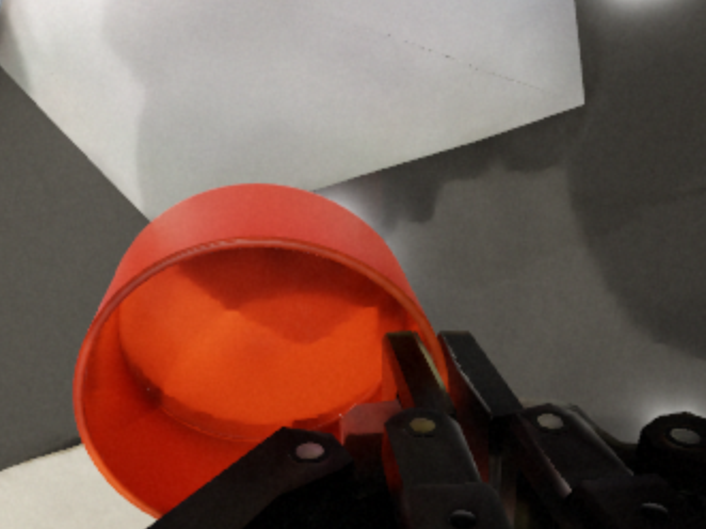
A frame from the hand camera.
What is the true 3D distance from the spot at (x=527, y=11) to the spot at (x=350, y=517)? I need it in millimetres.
~147 mm

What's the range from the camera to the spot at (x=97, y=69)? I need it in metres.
~0.213 m

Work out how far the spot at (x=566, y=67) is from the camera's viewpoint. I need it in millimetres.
~219 mm

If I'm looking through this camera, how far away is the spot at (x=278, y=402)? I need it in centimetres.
~19.8 cm

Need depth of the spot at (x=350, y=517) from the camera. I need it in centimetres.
~11.8 cm

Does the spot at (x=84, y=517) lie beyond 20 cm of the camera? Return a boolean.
true

